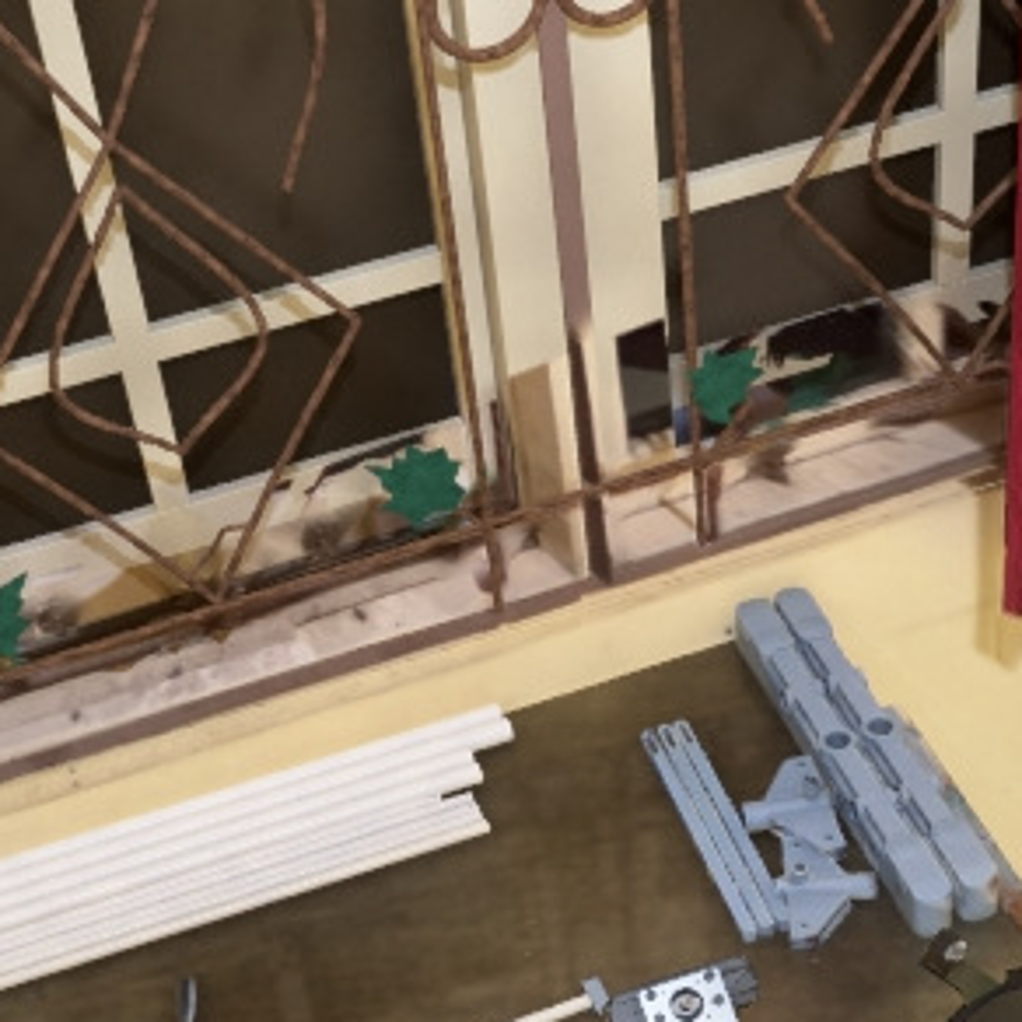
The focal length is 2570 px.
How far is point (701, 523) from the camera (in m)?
2.438
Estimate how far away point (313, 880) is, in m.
2.373
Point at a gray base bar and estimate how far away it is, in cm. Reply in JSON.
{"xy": [918, 876], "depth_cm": 224.8}
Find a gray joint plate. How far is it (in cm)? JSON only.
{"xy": [827, 883], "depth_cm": 228.3}
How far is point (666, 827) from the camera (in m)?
2.387
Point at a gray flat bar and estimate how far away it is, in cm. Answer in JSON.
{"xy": [757, 911], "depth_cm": 228.2}
